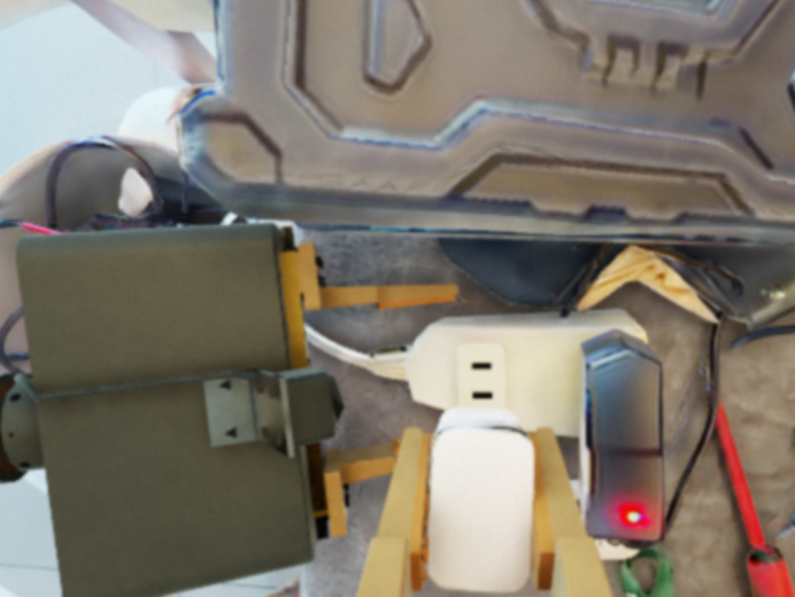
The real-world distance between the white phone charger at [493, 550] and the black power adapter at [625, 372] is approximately 0.087 meters.
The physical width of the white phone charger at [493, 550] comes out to 0.023 meters.
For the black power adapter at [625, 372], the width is 0.030 meters.
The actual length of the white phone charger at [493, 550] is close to 0.043 meters.
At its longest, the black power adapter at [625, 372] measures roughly 0.073 meters.
